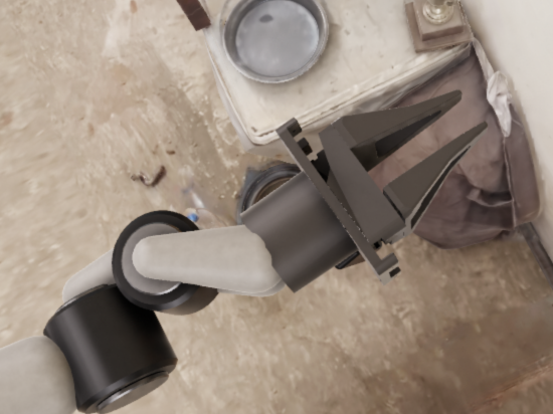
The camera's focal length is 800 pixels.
Prompt: Depth order question: does the point at [127, 167] come after the trophy located at [449, 26] going away from the camera?
Response: Yes

Prompt: What's the straight distance from the point at [207, 359] over to the point at [329, 385]? Give it in centimetres.
Response: 25 cm

Prompt: Is the camera more than 290 cm away from the round metal container located at [274, 19]?
Response: No

Prompt: What depth does the camera see the point at [207, 359] at? Give it in centimetres.
Response: 165 cm

